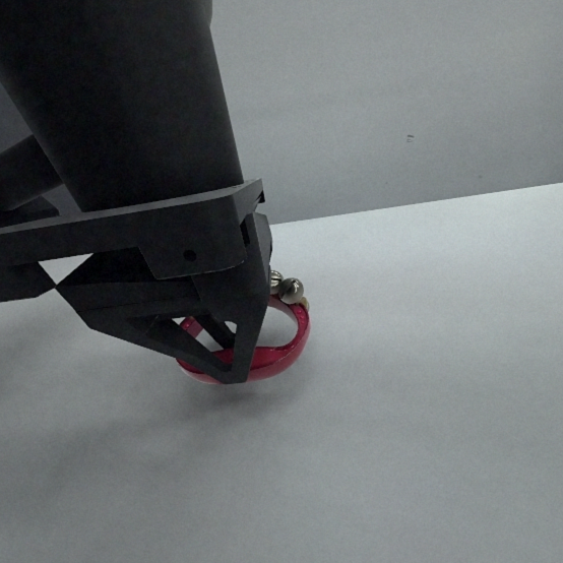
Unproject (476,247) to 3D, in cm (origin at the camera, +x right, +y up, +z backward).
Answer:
(27.6, 4.3, -29.1)

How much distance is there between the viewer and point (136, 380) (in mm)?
169

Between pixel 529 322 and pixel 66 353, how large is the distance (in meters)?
0.440

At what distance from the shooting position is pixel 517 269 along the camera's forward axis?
0.229m

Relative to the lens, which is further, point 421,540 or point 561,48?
point 561,48

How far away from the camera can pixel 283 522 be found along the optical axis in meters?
0.084

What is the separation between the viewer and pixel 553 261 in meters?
0.232

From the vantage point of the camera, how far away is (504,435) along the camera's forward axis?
0.329 ft

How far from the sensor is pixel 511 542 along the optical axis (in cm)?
7.1

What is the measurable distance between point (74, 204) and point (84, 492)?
1.882m

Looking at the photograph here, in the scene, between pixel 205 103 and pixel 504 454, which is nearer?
pixel 205 103

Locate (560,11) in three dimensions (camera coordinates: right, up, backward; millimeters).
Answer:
(870, 828, -692)

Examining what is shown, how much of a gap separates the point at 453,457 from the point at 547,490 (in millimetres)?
33

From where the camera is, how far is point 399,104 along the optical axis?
790mm

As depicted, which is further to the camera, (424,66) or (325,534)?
(424,66)

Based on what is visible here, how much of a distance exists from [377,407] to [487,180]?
1243mm

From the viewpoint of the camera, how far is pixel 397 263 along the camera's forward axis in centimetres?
28.3
